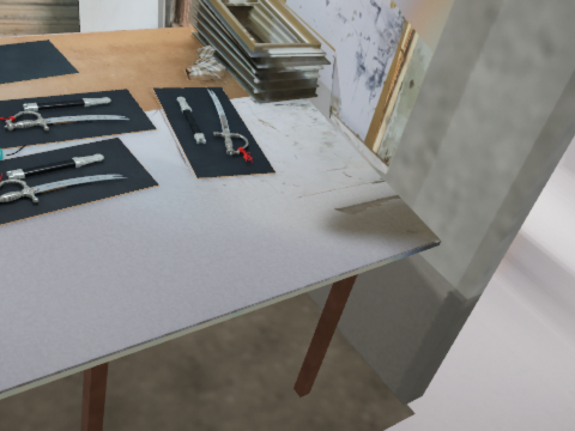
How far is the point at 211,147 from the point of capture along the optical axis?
6.762 ft

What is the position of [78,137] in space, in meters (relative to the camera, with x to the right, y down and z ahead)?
(-0.625, -0.235, 1.948)

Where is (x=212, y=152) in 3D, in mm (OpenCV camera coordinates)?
(-233, -195, 2042)

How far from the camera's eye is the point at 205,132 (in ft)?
6.964

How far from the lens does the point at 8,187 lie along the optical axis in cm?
170.6

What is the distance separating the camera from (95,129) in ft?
6.549

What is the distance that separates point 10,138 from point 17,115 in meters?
0.106

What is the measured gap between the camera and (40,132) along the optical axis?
6.312ft

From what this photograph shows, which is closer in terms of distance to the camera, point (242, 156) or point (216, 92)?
point (242, 156)

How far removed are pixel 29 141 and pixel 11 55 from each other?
526 millimetres

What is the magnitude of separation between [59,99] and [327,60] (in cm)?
94.6

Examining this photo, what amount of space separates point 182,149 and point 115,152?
0.207 m

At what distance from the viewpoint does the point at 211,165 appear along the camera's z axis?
198.6 centimetres

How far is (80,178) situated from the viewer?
178.5 centimetres

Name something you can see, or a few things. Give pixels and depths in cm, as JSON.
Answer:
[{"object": "black board", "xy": [47, 125], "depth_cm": 196.0}, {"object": "plaid cloth", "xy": [211, 65], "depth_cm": 242.7}]

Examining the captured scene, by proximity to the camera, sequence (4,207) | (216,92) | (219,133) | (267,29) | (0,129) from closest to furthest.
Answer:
(4,207) → (0,129) → (219,133) → (216,92) → (267,29)

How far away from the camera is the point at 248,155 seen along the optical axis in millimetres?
2041

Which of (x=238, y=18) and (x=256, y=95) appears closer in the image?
(x=256, y=95)
